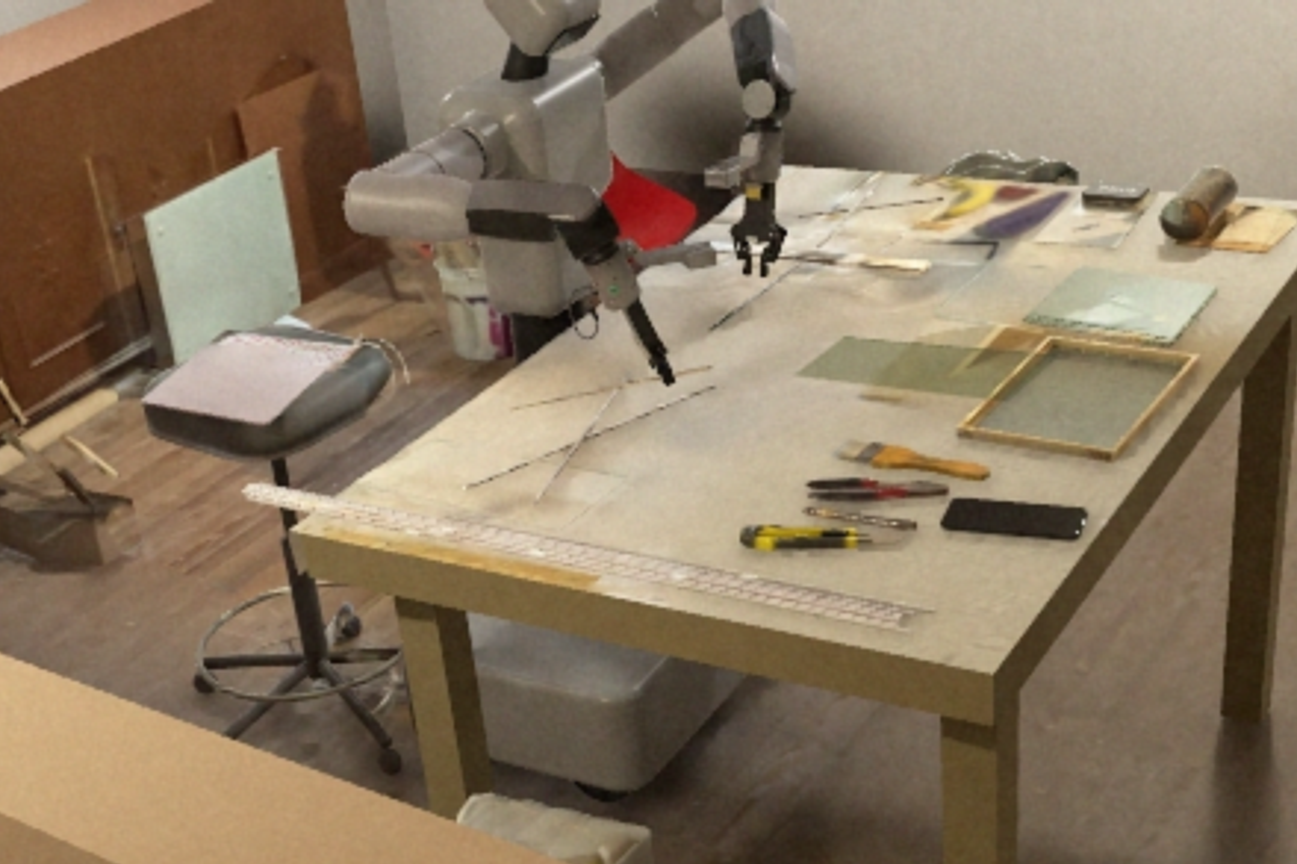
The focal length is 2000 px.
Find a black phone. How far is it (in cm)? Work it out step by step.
Pixel: (1071, 529)
Edge pixels: (943, 513), (1084, 525)
Size in pixels = √((1084 - 943)² + (525 - 513)²) = 142 px
True size ≈ 17.0 cm
Distance from the camera = focal length × true size / size in pixels = 2000 × 17.0 / 142 = 239.4 cm
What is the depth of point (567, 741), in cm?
358.6
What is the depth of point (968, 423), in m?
2.713
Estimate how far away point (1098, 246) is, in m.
3.220
